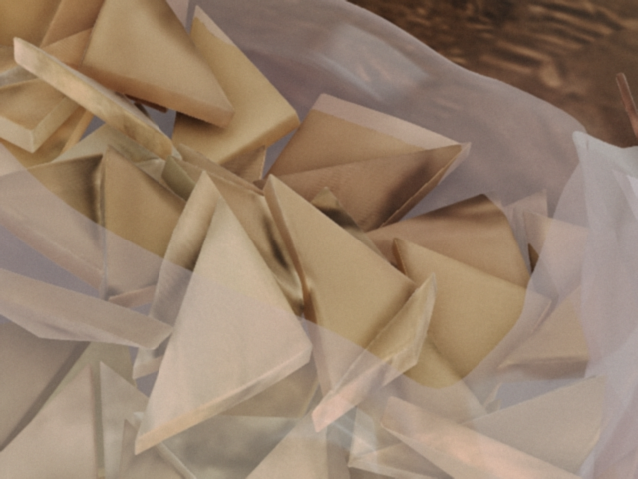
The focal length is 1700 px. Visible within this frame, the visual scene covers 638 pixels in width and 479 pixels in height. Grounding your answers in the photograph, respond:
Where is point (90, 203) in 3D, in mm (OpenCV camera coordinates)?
(-56, -9, 416)

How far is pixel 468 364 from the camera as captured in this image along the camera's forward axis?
0.42 metres

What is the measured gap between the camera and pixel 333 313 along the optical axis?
0.40m

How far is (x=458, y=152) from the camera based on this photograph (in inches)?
18.37

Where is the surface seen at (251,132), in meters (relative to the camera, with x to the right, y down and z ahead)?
(-0.019, -0.030, 0.470)

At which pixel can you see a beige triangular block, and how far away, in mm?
[156, 68], 459 mm

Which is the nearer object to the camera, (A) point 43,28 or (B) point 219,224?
(B) point 219,224

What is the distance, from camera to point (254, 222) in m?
0.41

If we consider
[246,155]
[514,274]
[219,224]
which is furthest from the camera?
[246,155]

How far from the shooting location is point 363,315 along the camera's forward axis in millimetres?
401

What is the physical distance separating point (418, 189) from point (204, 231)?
9.0cm

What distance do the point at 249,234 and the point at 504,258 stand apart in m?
0.07

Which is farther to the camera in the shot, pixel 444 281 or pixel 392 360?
pixel 444 281

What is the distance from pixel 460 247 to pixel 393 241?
21 mm

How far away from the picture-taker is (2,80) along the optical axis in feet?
1.52

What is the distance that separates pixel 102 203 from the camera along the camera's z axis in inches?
16.25

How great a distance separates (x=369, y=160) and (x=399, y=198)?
0.01 meters

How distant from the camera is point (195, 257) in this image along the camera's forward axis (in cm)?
38.4
